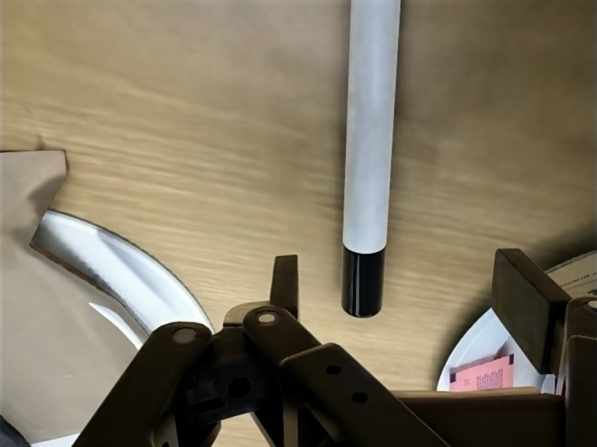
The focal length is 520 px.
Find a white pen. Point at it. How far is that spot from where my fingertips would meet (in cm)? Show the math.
Where the fingertips would meet: pixel (391, 270), depth ≈ 17.2 cm
White pen: pixel (368, 69), depth ≈ 17.3 cm
Forward = object depth - fingertip depth = 17.3 - 17.2 = 0.1 cm
Right of the fingertips ≈ -0.8 cm
Down from the fingertips ≈ -6.7 cm
Total distance = √(forward² + right² + down²) = √(0.1² + (-0.8)² + (-6.7)²) = 6.7 cm
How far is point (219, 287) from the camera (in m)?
0.243
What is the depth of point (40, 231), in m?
0.221
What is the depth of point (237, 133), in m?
0.202
